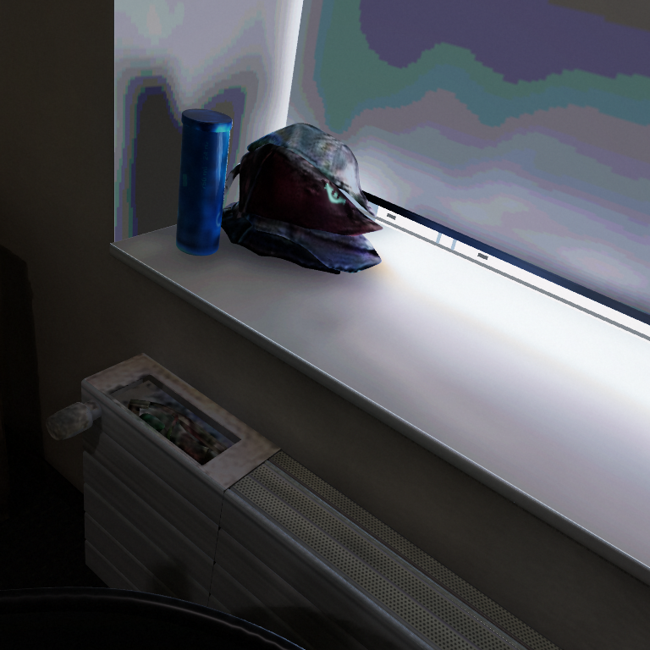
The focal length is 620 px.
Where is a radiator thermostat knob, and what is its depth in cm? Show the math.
Pixel: (72, 419)
Edge pixels: (67, 406), (80, 432)
Span in pixels = √((80 - 67)² + (432 - 406)²) = 29 px
Physical span ≈ 4.3 cm
Distance = focal length × physical span / span in pixels = 620 × 4.3 / 29 = 91.9 cm
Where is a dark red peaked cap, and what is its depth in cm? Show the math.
Pixel: (273, 168)
Edge pixels: (299, 225), (314, 165)
Span in pixels = √((314 - 299)² + (225 - 165)²) = 62 px
Physical span ≈ 9.9 cm
Distance = focal length × physical span / span in pixels = 620 × 9.9 / 62 = 99.0 cm
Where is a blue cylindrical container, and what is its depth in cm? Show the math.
Pixel: (197, 206)
Edge pixels: (195, 255), (207, 110)
Span in pixels = √((207 - 195)² + (255 - 110)²) = 145 px
Physical span ≈ 22.6 cm
Distance = focal length × physical span / span in pixels = 620 × 22.6 / 145 = 96.6 cm
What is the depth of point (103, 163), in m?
0.949
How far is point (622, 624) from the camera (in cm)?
67.7
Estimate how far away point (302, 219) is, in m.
0.974
